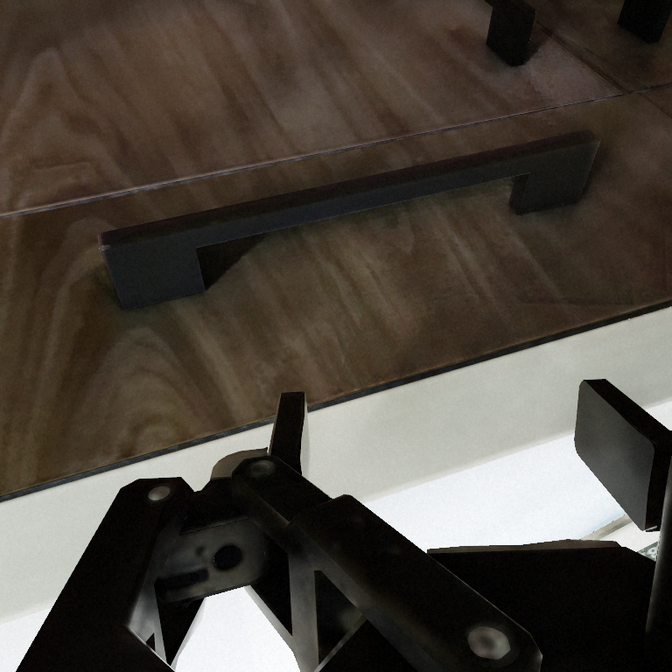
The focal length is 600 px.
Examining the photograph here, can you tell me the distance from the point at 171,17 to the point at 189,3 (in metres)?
0.027

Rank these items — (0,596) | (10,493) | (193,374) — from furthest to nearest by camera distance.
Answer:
(193,374) → (10,493) → (0,596)

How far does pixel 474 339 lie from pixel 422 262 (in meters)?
0.047

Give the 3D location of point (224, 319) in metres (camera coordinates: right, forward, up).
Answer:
(-0.045, 0.243, 0.007)

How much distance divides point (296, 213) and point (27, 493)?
13.9cm

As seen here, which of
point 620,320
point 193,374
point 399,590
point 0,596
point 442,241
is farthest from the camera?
point 442,241

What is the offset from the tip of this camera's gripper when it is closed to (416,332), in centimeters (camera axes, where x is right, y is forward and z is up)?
(0.3, 6.6, 2.1)

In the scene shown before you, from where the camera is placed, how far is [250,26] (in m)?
0.425

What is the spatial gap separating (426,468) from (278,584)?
9.0 cm

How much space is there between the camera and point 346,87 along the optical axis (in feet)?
1.213

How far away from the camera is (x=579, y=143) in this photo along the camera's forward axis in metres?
0.265

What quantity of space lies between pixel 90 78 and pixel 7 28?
4.20 inches

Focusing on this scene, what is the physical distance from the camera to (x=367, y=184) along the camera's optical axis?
24.6cm

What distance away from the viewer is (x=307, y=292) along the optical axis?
25.2cm

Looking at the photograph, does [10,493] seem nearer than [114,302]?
Yes

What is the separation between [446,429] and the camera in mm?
206

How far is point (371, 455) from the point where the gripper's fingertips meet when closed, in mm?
39

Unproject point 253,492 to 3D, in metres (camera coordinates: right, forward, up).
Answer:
(-0.015, 0.108, -0.028)

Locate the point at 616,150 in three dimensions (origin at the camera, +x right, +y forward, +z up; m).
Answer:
(0.151, 0.322, 0.100)

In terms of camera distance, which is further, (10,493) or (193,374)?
(193,374)

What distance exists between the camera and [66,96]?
36.3 centimetres

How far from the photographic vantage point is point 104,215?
287mm

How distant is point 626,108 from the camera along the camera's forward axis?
1.149 feet

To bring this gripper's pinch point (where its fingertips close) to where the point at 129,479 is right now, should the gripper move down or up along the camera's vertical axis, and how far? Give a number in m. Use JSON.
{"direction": "down", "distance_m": 0.026}

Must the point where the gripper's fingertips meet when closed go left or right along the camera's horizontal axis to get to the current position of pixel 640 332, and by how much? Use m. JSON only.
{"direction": "right", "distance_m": 0.091}

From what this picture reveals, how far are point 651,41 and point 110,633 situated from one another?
469 mm

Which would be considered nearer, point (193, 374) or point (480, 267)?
point (193, 374)
